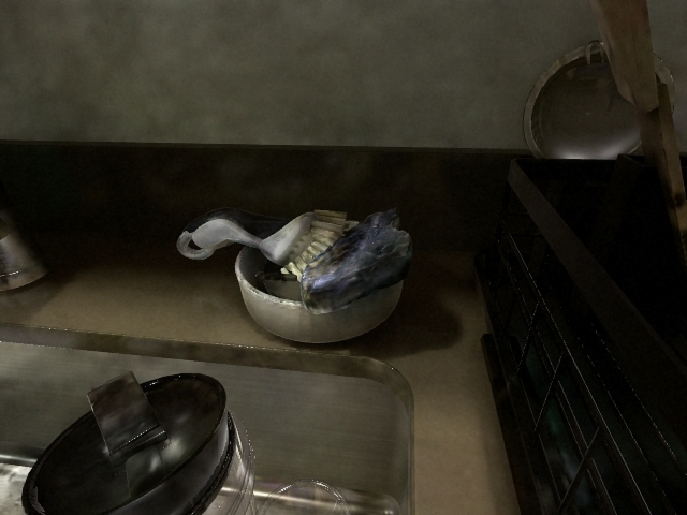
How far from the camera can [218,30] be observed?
332 millimetres

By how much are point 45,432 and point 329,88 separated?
0.431 meters

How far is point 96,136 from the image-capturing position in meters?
0.399

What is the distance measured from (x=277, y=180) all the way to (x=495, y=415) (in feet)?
0.882

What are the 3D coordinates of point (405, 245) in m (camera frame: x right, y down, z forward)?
(0.035, -0.007, 0.221)

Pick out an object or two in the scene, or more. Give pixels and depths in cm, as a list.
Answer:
- brown wooden spatula (658, 144): 19.6 cm
- scrub brush (303, 238): 28.5 cm

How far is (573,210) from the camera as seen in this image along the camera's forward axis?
0.287 m

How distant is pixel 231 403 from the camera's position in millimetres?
324

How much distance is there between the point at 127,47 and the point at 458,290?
1.202 feet

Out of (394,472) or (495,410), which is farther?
(394,472)

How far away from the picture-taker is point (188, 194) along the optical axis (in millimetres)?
394

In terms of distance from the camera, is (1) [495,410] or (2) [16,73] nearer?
(1) [495,410]

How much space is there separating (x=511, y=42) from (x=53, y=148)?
43.8 centimetres

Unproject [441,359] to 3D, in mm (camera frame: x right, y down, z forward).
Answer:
(66, 69, 262)

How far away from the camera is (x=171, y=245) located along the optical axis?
412 millimetres

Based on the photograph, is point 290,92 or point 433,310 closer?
point 433,310

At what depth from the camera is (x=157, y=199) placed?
0.402 m

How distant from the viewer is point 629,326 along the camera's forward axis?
12.1 cm
